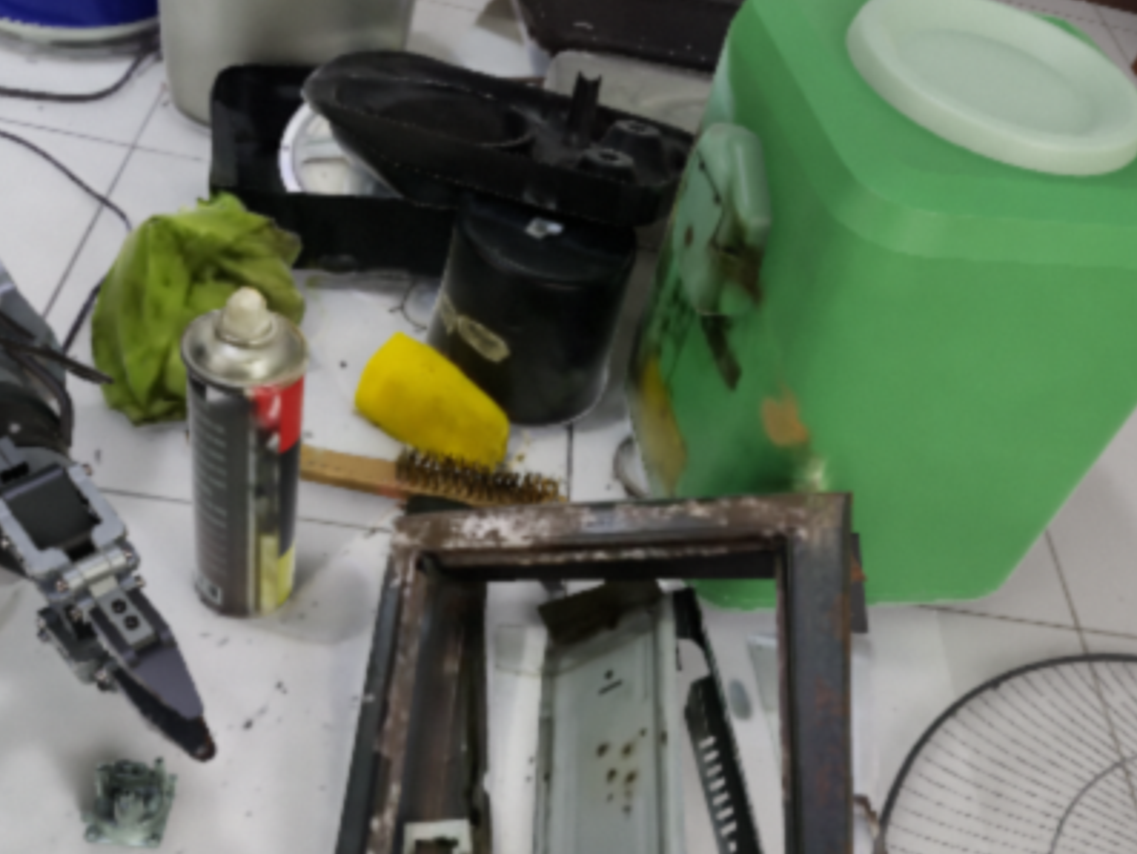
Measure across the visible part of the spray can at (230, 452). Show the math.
Physical size ~ 6.1 cm
Opposite edges: (189, 452), (300, 452)
Size in the image = 300 - 189 = 111 px
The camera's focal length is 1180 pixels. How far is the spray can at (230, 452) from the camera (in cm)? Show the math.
Depth = focal length * physical size / size in the image = 1180 * 6.1 / 111 = 64.8 cm
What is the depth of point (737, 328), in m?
0.73
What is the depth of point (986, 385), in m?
0.69
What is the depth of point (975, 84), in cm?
68.4
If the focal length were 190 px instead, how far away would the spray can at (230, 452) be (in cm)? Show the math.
Depth = focal length * physical size / size in the image = 190 * 6.1 / 111 = 10.4 cm
